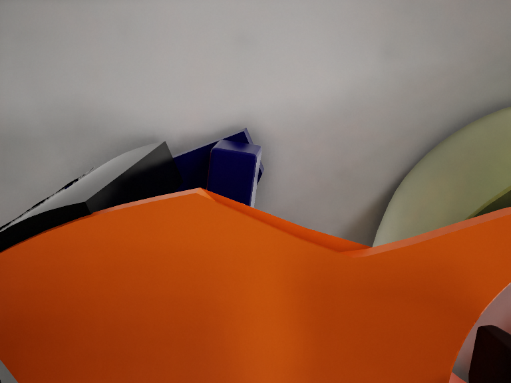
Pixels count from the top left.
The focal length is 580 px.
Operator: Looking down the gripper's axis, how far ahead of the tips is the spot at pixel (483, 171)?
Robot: About 14 mm
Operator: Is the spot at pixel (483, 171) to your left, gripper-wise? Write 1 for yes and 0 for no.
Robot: 0
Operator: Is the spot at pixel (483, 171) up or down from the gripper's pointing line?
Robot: Up
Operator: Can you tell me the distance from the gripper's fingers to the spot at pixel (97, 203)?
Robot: About 40 mm
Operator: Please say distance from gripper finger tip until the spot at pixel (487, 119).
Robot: About 79 mm
